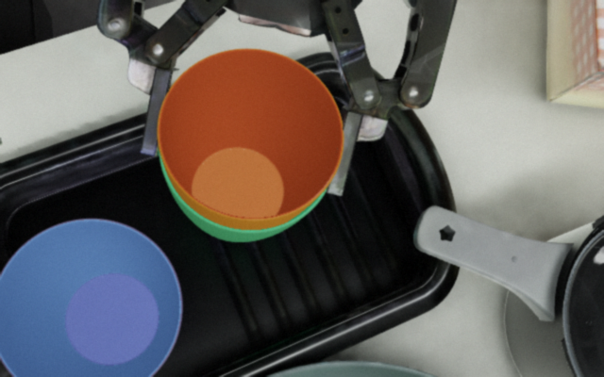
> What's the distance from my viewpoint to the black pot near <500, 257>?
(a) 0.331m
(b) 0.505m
(a) 0.331m
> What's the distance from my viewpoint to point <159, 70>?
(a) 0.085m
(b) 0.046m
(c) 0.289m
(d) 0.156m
(c) 0.289m
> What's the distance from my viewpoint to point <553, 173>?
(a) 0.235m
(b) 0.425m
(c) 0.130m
(b) 0.425m
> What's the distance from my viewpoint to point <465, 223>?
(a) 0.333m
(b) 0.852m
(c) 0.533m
(a) 0.333m
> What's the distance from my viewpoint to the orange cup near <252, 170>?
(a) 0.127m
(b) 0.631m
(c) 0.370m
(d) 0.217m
(c) 0.370m
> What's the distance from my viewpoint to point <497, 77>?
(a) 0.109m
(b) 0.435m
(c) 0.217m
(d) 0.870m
(b) 0.435m
